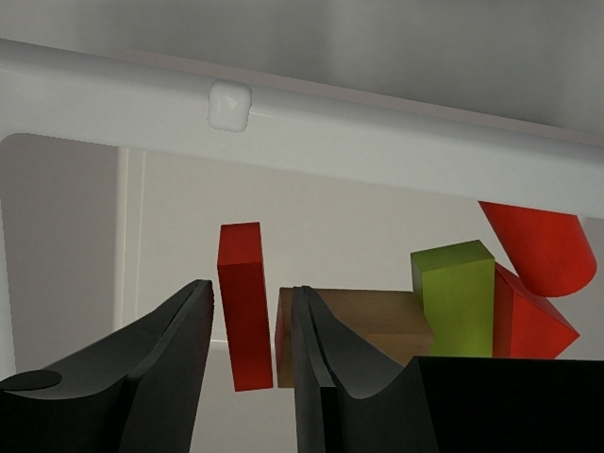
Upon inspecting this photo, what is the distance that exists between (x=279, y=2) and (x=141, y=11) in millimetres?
38

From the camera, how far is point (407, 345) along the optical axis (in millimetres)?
161

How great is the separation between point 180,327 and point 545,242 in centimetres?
11.1

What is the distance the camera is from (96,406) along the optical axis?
64 millimetres

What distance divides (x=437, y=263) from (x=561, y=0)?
8.7 cm

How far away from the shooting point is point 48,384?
6.8 cm

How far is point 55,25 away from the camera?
0.131 meters

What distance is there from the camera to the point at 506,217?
14.7 cm

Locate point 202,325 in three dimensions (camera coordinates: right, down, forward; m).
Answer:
(-0.027, 0.027, 0.133)

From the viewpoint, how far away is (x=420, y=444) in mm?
34

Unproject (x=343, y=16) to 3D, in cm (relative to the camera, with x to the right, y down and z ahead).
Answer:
(1.2, -6.0, 13.7)

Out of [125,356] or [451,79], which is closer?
[125,356]

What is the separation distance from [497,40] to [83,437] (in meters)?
0.146

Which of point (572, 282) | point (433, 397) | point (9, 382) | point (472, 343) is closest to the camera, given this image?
point (433, 397)

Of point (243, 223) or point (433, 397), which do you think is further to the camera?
point (243, 223)

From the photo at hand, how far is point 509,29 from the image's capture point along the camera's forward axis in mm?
144

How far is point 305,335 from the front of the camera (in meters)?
0.101
